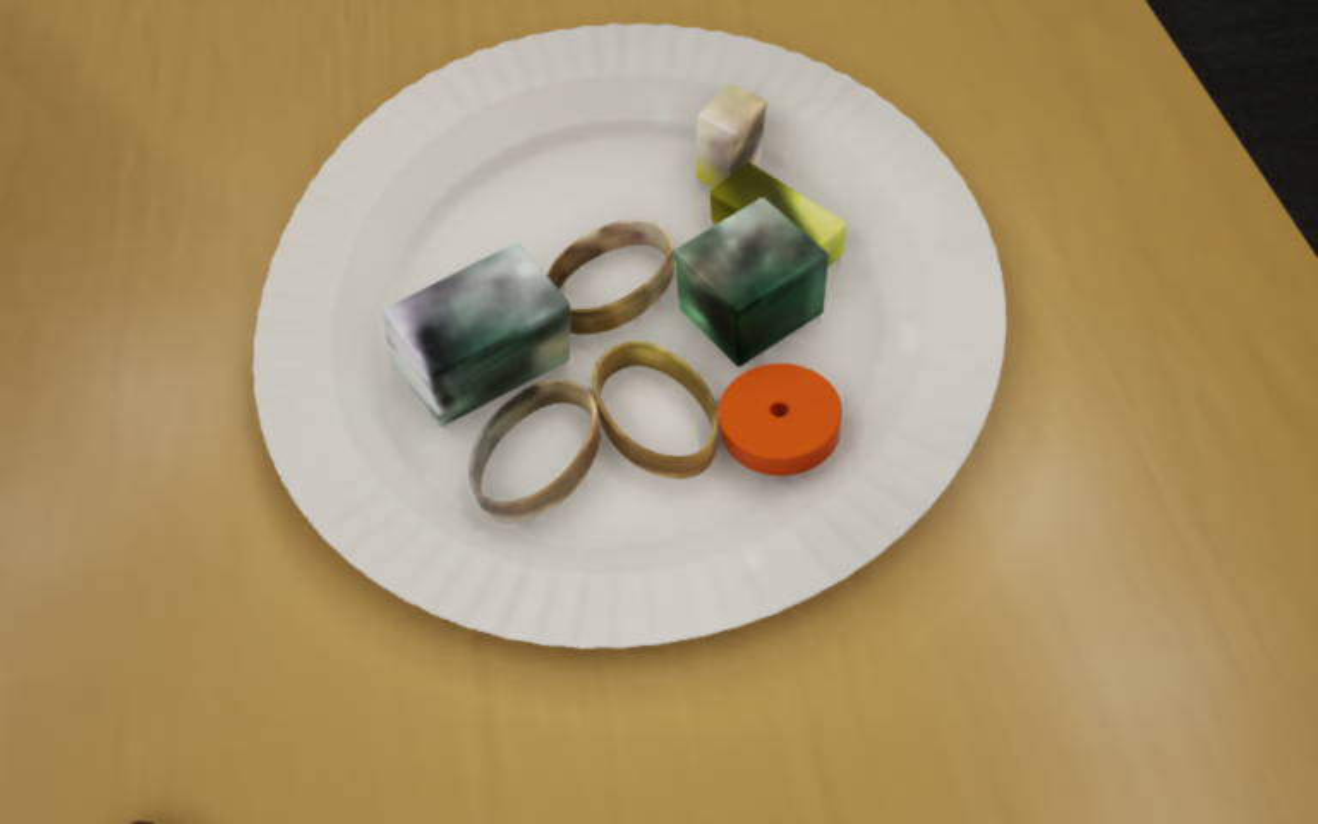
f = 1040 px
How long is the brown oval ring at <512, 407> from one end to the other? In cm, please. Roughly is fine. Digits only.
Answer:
5
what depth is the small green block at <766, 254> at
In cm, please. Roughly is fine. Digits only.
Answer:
30
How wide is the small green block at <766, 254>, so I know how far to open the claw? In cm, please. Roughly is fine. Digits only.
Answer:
4
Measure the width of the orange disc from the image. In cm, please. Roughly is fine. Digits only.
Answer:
3
